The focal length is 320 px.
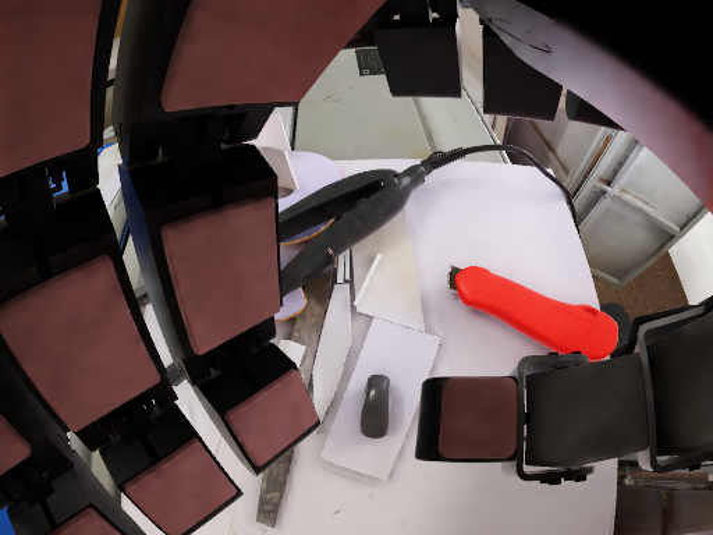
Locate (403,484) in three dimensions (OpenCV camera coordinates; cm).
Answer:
(3.2, 14.7, 18.2)

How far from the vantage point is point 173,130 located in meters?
0.047

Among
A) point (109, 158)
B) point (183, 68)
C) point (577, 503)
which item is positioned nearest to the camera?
point (183, 68)

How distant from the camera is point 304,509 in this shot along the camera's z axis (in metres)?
0.176

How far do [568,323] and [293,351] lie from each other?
0.209m

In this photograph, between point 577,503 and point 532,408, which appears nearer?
point 532,408

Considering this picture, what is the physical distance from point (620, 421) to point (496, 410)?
0.036 metres

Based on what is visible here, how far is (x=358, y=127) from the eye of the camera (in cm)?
35.5

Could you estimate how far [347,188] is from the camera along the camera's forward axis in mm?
252

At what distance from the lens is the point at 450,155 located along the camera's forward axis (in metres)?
0.275

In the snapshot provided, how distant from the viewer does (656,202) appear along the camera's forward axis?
0.835 metres

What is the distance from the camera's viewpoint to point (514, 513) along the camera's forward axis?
0.161 meters

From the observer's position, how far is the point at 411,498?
0.578 feet

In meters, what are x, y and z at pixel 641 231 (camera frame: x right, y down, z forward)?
(1.221, -0.152, 0.982)

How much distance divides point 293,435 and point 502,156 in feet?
1.163

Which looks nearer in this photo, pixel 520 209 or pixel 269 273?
pixel 269 273

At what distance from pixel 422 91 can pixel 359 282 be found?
16.9cm
